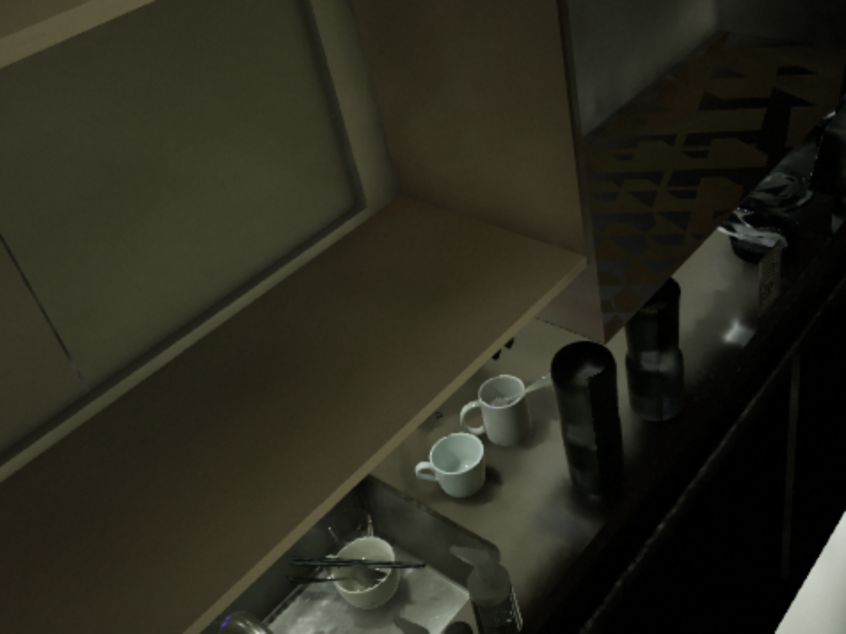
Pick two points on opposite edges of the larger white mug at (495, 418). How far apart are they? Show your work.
Actual size ≈ 11.5 cm
Endpoints: (495, 376), (495, 443)
Apparent size = 443 − 376 = 67 px
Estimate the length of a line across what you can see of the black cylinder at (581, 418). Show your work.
Actual size ≈ 9.1 cm
Endpoints: (560, 420), (619, 415)
Apparent size = √((619 − 560)² + (420 − 415)²) = 59 px
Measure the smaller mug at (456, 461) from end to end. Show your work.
Actual size ≈ 9.8 cm
Endpoints: (442, 488), (471, 435)
Apparent size = √((471 − 442)² + (488 − 435)²) = 60 px
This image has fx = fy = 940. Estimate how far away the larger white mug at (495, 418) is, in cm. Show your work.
Distance = focal length × actual size ÷ apparent size = 940 × 11.5 ÷ 67 = 161.3 cm
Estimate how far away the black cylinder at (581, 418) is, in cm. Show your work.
Distance = focal length × actual size ÷ apparent size = 940 × 9.1 ÷ 59 = 145.0 cm
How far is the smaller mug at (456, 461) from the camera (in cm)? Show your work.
Distance = focal length × actual size ÷ apparent size = 940 × 9.8 ÷ 60 = 153.5 cm
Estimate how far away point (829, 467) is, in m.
2.267
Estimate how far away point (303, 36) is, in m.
1.050
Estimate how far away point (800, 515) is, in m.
2.178
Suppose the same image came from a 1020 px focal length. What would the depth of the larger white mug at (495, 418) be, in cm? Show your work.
Distance = focal length × actual size ÷ apparent size = 1020 × 11.5 ÷ 67 = 175.1 cm
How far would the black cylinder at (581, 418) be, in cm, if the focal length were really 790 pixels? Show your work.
Distance = focal length × actual size ÷ apparent size = 790 × 9.1 ÷ 59 = 121.8 cm
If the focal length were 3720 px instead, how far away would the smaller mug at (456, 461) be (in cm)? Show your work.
Distance = focal length × actual size ÷ apparent size = 3720 × 9.8 ÷ 60 = 607.6 cm
